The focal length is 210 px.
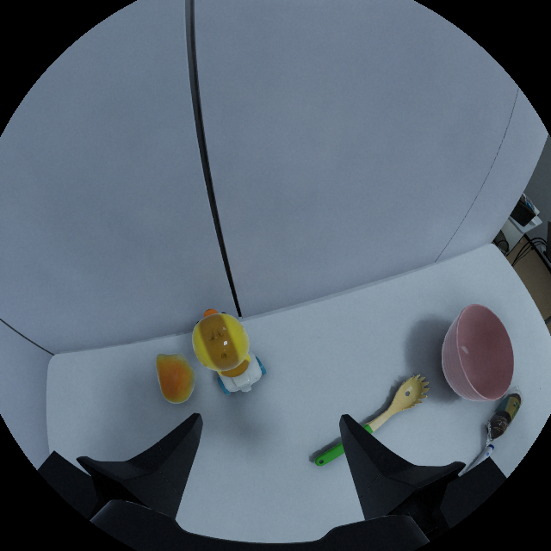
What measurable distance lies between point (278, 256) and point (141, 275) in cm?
13.9

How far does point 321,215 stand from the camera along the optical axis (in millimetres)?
189

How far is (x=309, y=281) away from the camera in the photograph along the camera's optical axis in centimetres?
27.2

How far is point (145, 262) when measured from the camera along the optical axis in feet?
0.547

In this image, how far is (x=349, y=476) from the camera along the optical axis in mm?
160

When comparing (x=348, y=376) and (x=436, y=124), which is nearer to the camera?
(x=436, y=124)

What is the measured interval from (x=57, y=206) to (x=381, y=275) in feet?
1.381

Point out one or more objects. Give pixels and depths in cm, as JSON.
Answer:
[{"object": "pink bowl", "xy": [476, 343], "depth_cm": 23.0}, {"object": "yellow duck toy", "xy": [213, 335], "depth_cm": 15.3}, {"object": "pasta fork", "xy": [416, 394], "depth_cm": 21.1}]

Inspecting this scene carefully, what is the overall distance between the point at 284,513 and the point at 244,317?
0.275 metres

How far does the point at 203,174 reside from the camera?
0.128 metres

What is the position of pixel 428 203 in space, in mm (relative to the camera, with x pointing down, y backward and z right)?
(-93, -214, 197)

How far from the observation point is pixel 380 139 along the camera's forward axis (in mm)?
136

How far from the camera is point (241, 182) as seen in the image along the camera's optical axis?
0.142m

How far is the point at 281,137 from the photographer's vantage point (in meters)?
0.122

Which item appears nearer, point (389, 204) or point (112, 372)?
point (389, 204)

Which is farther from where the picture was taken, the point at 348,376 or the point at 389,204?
the point at 348,376

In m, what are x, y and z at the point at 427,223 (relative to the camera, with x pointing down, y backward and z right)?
(-0.076, -0.247, 0.221)

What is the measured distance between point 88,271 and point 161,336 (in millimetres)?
157
